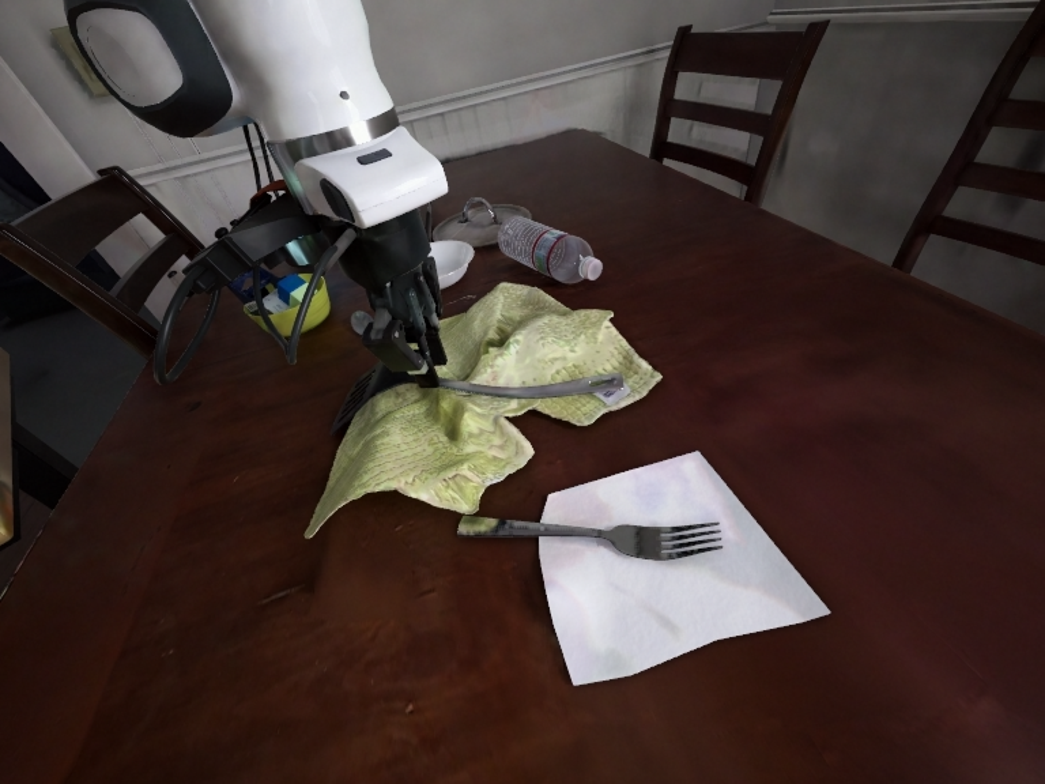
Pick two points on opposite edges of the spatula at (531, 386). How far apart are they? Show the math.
Actual span: about 18.3 cm
Edges: (444, 389), (623, 384)
Span in pixels = sqrt((623 - 444)^2 + (389 - 384)^2) = 179 px
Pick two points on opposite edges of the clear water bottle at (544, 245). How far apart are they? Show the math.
Actual span: about 6.2 cm
Edges: (536, 269), (551, 227)
Span in pixels = sqrt((551 - 536)^2 + (269 - 227)^2) = 45 px
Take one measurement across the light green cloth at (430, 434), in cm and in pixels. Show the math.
Actual span: about 37.5 cm
Edges: (313, 515), (610, 310)
Span in pixels = sqrt((610 - 313)^2 + (515 - 310)^2) = 361 px
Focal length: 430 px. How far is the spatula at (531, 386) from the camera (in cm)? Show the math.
Depth = focal length * actual span / span in pixels = 430 * 18.3 / 179 = 44.0 cm
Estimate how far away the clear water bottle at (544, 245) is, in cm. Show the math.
Depth = focal length * actual span / span in pixels = 430 * 6.2 / 45 = 59.2 cm
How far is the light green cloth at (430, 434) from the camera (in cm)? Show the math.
Depth = focal length * actual span / span in pixels = 430 * 37.5 / 361 = 44.7 cm
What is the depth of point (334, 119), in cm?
25.6
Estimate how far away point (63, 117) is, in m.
0.978
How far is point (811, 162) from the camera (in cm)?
123.9
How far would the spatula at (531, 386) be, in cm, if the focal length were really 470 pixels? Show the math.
Depth = focal length * actual span / span in pixels = 470 * 18.3 / 179 = 48.1 cm
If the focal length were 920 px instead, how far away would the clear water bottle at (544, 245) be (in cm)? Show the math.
Depth = focal length * actual span / span in pixels = 920 * 6.2 / 45 = 126.8 cm
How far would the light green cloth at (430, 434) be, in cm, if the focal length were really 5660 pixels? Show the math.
Depth = focal length * actual span / span in pixels = 5660 * 37.5 / 361 = 588.0 cm
